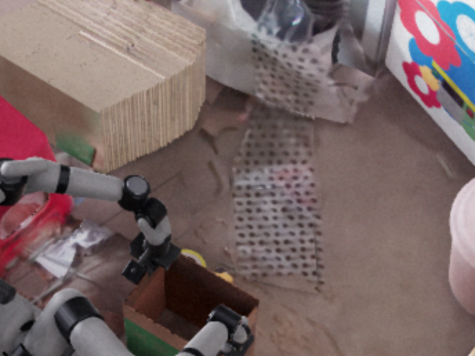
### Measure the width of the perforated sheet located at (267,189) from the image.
0.8 feet

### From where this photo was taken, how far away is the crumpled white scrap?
14.4 feet

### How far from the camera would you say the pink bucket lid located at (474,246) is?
13.3 feet

